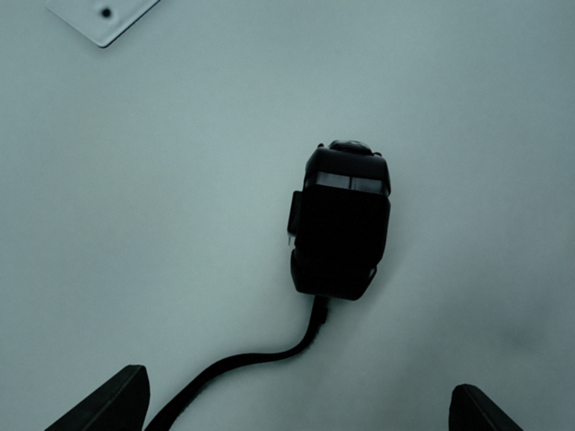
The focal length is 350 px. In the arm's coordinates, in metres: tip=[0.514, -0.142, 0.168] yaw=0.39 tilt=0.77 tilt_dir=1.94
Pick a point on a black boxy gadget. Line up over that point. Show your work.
Black boxy gadget: pixel (338, 246)
Going straight down, the gripper lands at: (290, 352)
Error right in the picture ~ 0.018 m
Error up in the picture ~ 0.052 m
Picture right, in the arm's axes = (cos(yaw), sin(yaw)) = (cos(0.39), sin(0.39)) = (0.925, 0.380)
Picture up, in the arm's axes = (-sin(yaw), cos(yaw)) = (-0.380, 0.925)
Move = error right * picture right + error up * picture up = 0.018 * (0.925, 0.380) + 0.052 * (-0.380, 0.925) = (-0.003, 0.055) m
Goal = tip + move = (0.514, -0.142) + (-0.003, 0.055) = (0.511, -0.087) m
Length of the move = sqrt((-0.003)**2 + 0.055**2) = 0.055 m
Lined up already (within 0.02 m)? 0.055 >= 0.02, so no
